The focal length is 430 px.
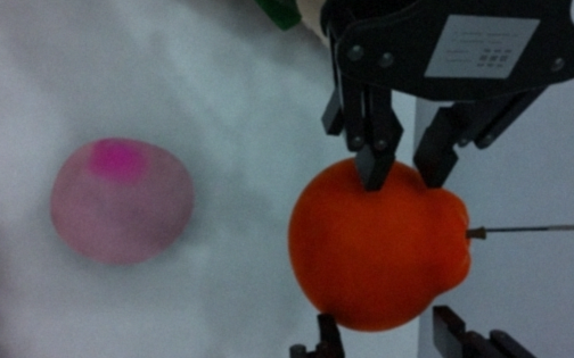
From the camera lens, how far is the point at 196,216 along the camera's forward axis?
0.892 ft

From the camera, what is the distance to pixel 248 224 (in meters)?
0.29

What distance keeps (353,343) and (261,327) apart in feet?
0.30

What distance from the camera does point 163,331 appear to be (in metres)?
0.25

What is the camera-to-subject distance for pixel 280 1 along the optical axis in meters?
0.29

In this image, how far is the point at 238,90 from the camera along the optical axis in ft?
0.99

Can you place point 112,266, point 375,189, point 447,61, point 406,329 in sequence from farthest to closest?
1. point 406,329
2. point 112,266
3. point 375,189
4. point 447,61

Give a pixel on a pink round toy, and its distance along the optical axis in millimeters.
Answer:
(112, 181), 187 millimeters

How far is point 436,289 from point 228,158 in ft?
0.53

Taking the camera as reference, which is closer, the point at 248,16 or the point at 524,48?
the point at 524,48

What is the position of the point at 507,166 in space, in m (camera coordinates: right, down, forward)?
(0.192, -0.011, 0.368)

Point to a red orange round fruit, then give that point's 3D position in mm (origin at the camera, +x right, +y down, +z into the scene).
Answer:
(393, 247), at (43, 28, 173)

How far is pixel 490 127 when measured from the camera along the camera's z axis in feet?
0.54

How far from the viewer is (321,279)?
0.18m

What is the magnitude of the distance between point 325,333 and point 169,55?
0.648 ft

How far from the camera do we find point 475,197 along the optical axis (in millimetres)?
383

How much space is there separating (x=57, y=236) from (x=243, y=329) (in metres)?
0.13

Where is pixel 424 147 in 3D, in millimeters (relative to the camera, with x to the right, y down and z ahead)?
(59, -14, 182)

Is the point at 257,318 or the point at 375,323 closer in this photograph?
the point at 375,323
